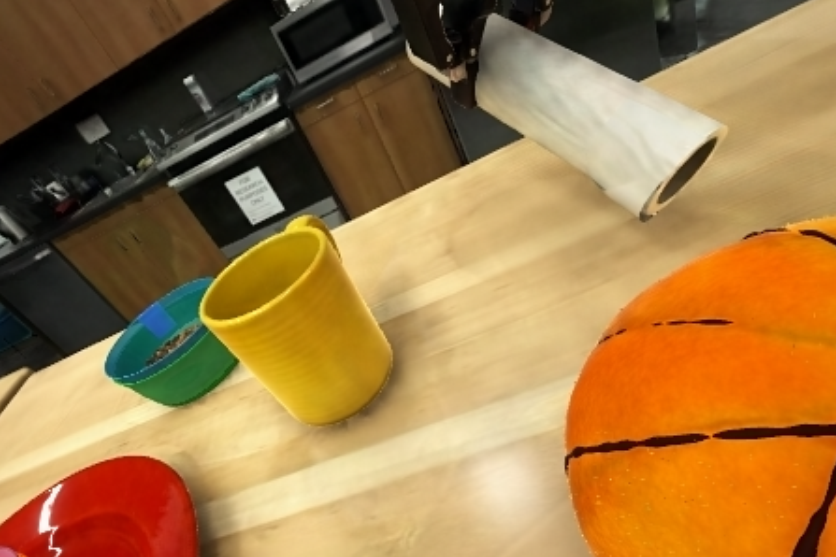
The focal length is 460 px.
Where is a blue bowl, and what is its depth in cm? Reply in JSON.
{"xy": [178, 316], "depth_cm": 45.5}
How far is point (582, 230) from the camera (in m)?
0.320
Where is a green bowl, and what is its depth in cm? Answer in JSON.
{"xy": [195, 367], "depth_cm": 36.5}
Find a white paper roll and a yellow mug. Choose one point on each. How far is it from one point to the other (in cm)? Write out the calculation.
White paper roll: pixel (655, 157), depth ≈ 23.0 cm
Yellow mug: pixel (326, 324), depth ≈ 25.2 cm
Difference in the image plane ≈ 18.6 cm
Depth difference = 25.2 − 23.0 = 2.2 cm
Distance = √(difference in the image plane² + depth difference²) = √(18.6² + 2.2²) = 18.7 cm
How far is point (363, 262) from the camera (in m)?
0.432
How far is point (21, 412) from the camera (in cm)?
55.1
